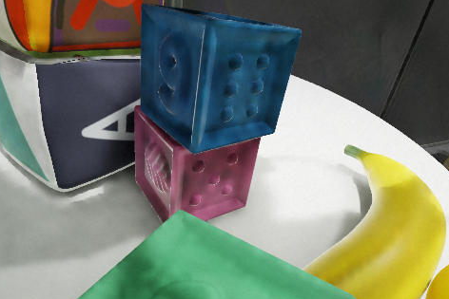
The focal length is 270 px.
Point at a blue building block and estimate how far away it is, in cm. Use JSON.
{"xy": [234, 62], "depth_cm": 10.9}
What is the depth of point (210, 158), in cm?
14.3
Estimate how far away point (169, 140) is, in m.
0.127
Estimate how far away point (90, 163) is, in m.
0.160
